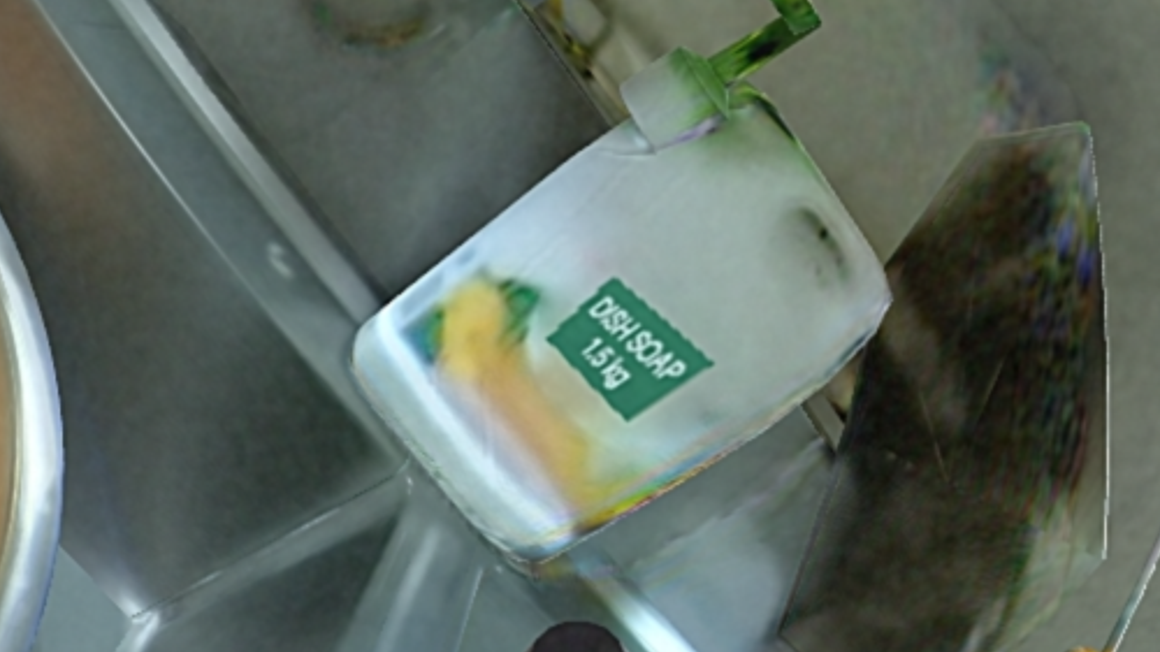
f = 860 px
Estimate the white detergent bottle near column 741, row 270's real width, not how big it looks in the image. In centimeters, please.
Around 14.7 cm
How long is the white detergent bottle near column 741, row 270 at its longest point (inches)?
Around 9.0 in
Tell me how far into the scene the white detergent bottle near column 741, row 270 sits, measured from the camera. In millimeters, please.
Around 356 mm
